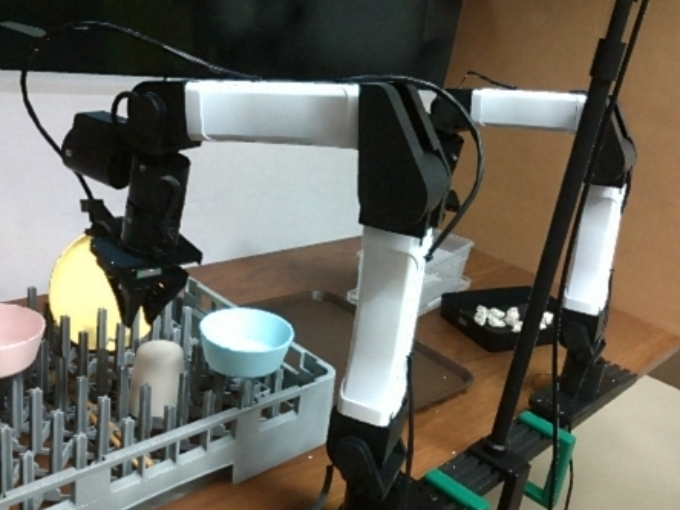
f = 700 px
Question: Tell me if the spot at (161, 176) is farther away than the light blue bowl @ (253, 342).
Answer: no

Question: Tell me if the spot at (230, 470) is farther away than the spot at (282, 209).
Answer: no

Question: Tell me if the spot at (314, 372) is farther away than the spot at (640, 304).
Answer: no

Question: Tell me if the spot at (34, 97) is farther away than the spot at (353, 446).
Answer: yes

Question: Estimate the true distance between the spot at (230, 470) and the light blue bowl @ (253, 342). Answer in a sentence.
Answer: The direct distance between the spot at (230, 470) and the light blue bowl @ (253, 342) works out to 19.3 cm.

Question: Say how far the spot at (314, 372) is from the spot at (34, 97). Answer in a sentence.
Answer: Going straight from the spot at (314, 372) to the spot at (34, 97) covers 62.5 cm.

